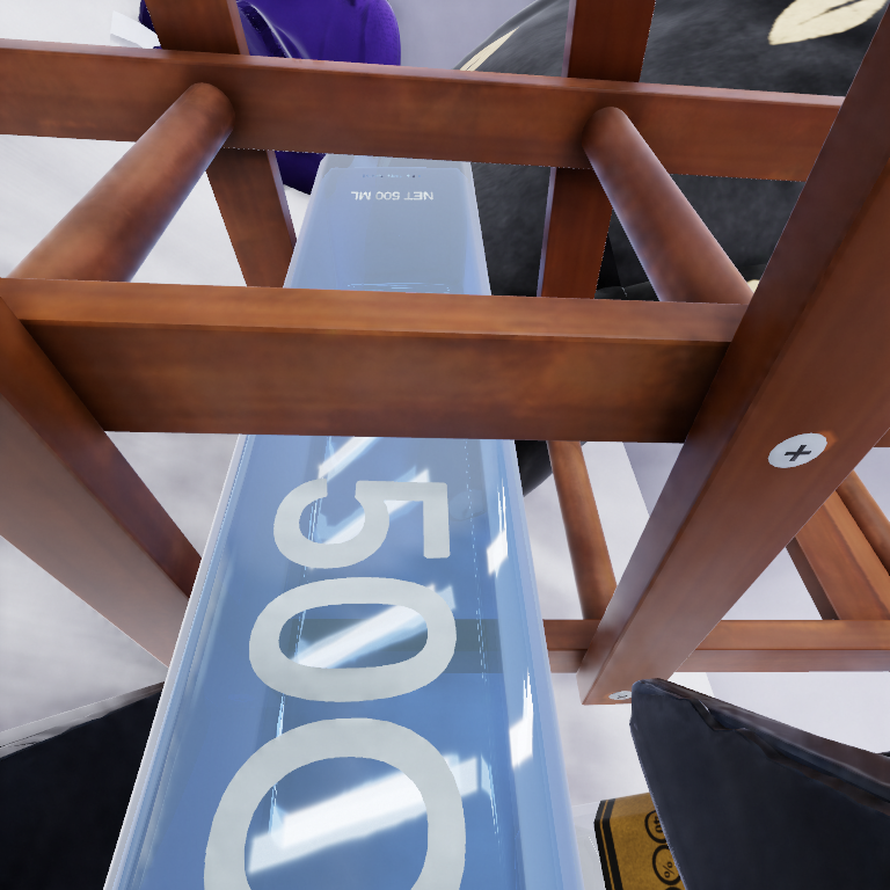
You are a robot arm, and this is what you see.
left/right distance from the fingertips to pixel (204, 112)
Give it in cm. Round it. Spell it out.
left five centimetres

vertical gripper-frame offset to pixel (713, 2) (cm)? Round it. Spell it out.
up fifteen centimetres

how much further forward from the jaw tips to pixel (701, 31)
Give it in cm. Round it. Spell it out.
twenty-four centimetres

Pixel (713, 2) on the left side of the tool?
no

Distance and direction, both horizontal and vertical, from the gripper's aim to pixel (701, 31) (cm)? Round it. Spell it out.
right twelve centimetres / up fourteen centimetres

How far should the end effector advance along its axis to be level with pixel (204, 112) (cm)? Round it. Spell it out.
eight centimetres

